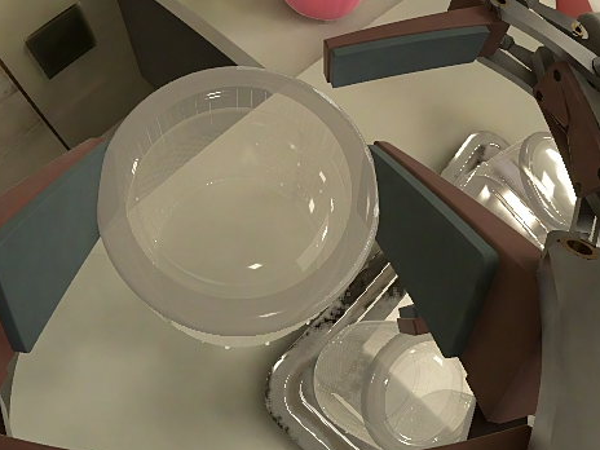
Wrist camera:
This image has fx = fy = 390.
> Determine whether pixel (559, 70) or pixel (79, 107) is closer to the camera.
The nearer one is pixel (559, 70).
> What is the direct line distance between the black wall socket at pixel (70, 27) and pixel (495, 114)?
Roughly 539 millimetres.
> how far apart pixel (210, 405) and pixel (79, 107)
Around 565 millimetres.
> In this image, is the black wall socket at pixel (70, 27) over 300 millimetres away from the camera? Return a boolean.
True
